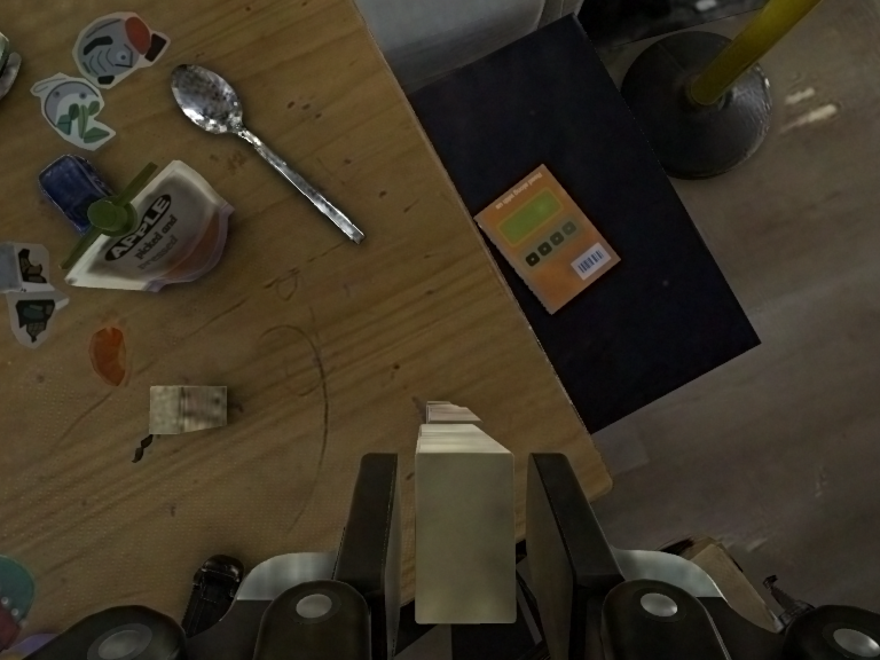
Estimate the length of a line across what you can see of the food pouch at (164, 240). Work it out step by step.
Real size: about 7.8 cm
Edge pixels: (117, 288), (214, 191)
Apparent size = sqrt((214 - 117)^2 + (288 - 191)^2) = 137 px
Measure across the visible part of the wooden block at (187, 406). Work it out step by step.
Real size: about 2.5 cm
Edge pixels: (187, 386), (187, 431)
Apparent size = 431 - 386 = 45 px
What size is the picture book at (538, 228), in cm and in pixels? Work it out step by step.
Real size: about 19.4 cm
Edge pixels: (508, 190), (585, 287)
Apparent size = sqrt((585 - 508)^2 + (287 - 190)^2) = 124 px
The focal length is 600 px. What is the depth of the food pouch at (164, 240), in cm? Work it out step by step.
Distance from the camera = focal length * real size / apparent size = 600 * 7.8 / 137 = 34.2 cm
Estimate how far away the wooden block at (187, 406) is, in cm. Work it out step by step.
Distance from the camera = focal length * real size / apparent size = 600 * 2.5 / 45 = 33.3 cm
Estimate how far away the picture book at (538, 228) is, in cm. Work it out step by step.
Distance from the camera = focal length * real size / apparent size = 600 * 19.4 / 124 = 93.9 cm
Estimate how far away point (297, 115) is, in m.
0.407
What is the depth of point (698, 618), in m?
0.065
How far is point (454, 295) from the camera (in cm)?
39.7
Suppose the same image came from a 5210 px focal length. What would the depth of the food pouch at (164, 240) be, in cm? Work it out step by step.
Distance from the camera = focal length * real size / apparent size = 5210 * 7.8 / 137 = 296.6 cm
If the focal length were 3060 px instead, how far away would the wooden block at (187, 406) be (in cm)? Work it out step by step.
Distance from the camera = focal length * real size / apparent size = 3060 * 2.5 / 45 = 170.0 cm
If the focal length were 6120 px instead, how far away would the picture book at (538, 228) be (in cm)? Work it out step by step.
Distance from the camera = focal length * real size / apparent size = 6120 * 19.4 / 124 = 957.5 cm
